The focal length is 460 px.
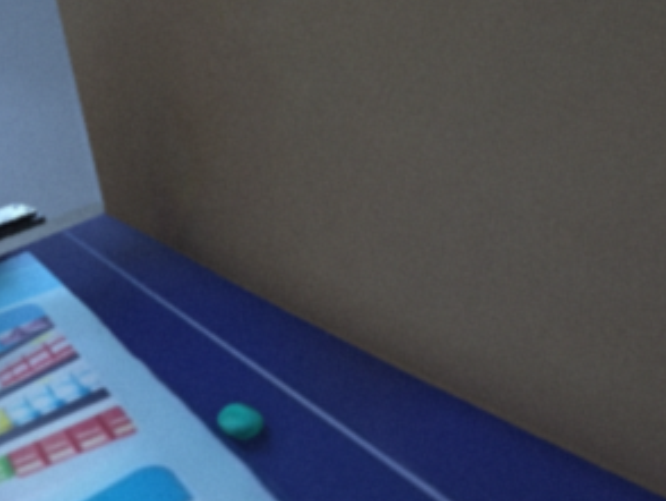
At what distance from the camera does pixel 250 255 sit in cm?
42.9

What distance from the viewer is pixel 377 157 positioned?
31.3 cm

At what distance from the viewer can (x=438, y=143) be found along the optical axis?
11.32 inches

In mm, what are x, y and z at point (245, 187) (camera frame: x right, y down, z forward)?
(-84, -52, 402)

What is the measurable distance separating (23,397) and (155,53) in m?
0.337

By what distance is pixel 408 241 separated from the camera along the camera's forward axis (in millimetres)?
318

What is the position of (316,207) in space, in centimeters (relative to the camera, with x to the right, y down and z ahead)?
(-2.2, -2.9, 35.7)

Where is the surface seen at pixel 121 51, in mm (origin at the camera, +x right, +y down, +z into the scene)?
(-234, -212, 473)

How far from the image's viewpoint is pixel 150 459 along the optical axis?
0.253 metres

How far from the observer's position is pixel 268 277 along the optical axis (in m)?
0.422

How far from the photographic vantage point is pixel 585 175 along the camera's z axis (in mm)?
254

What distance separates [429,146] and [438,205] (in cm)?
3.3

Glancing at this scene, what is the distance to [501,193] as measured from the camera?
276 millimetres

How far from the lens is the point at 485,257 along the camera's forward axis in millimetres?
292
